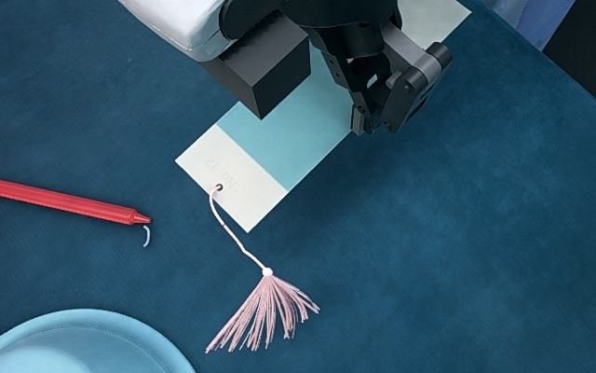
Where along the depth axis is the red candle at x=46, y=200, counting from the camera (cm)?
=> 51.2 cm
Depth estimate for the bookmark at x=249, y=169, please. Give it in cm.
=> 34.1 cm
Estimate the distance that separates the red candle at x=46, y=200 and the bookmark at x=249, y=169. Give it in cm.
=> 26.5 cm
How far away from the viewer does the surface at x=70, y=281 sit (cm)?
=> 50.3 cm
